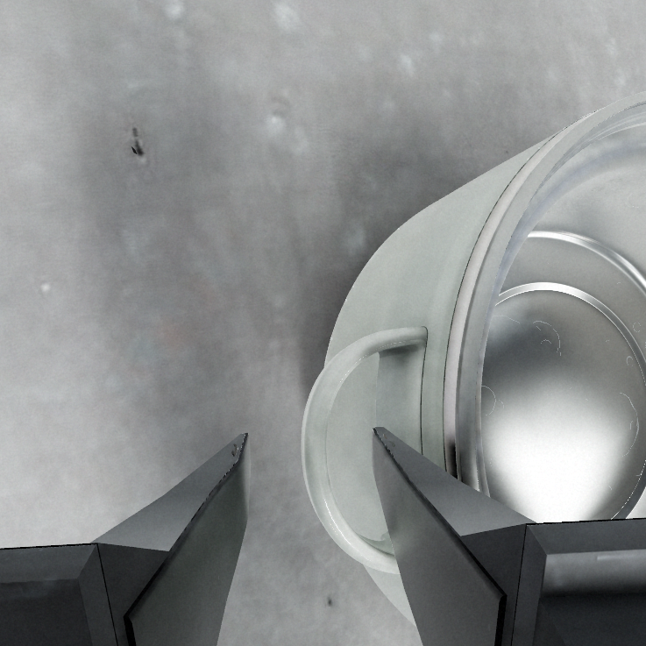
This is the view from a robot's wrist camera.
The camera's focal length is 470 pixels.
The point at (432, 628) — depth, in millimetres?
=> roughly 91 millimeters
So how far away from us is the point at (138, 615) in this picture, in millimetres?
=> roughly 64 millimeters
From this vantage point, how far off is the point at (222, 165), in millimetres?
=> roughly 257 millimeters
